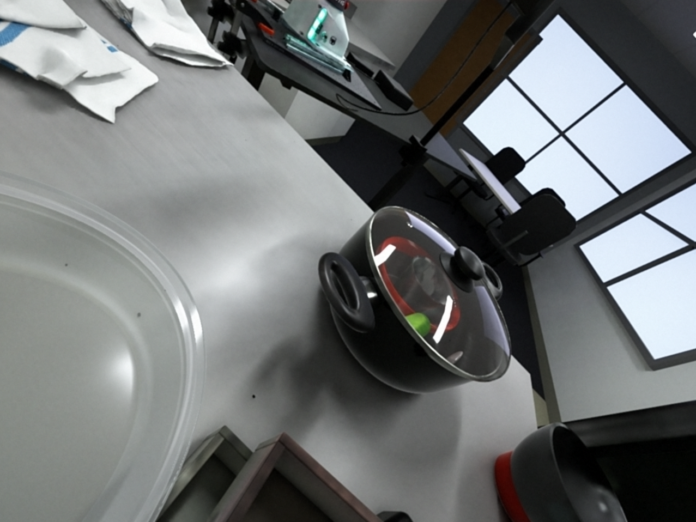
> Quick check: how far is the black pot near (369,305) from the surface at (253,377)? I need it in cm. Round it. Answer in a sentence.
distance from the black pot near (369,305) to the surface at (253,377) is roughly 13 centimetres
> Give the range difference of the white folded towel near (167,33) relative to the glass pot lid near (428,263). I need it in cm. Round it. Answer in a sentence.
How much farther the white folded towel near (167,33) is than the glass pot lid near (428,263) from the camera: 17 centimetres.
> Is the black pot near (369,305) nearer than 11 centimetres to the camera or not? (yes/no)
no
